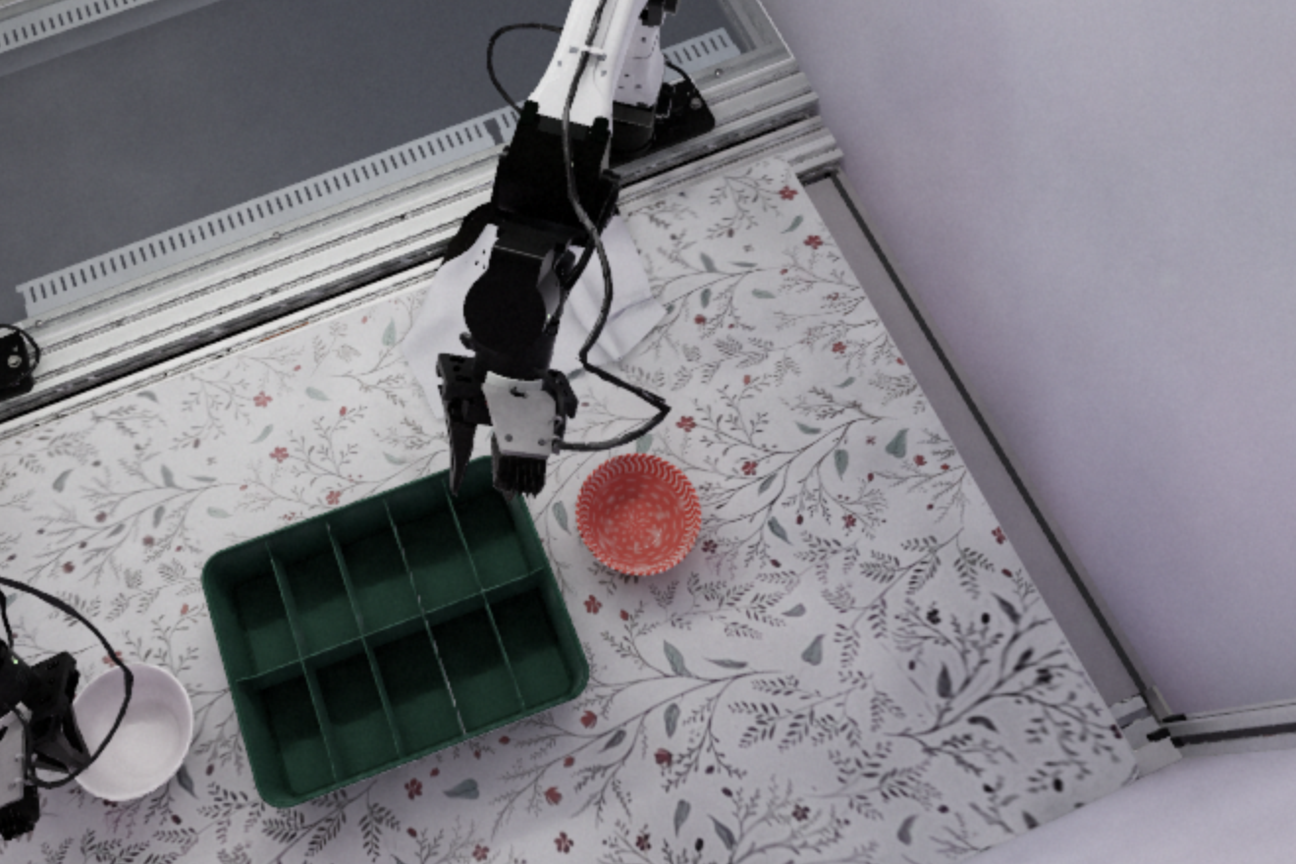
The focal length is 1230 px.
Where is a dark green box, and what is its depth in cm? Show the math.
Location: (313, 631)
Opposite edges: (229, 688), (551, 568)
Size in pixels = √((551 − 229)² + (688 − 568)²) = 344 px
True size ≈ 31.1 cm
Distance = focal length × true size / size in pixels = 1230 × 31.1 / 344 = 111.2 cm
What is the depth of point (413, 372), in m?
1.293
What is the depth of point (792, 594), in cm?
118.7
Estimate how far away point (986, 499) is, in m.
1.255
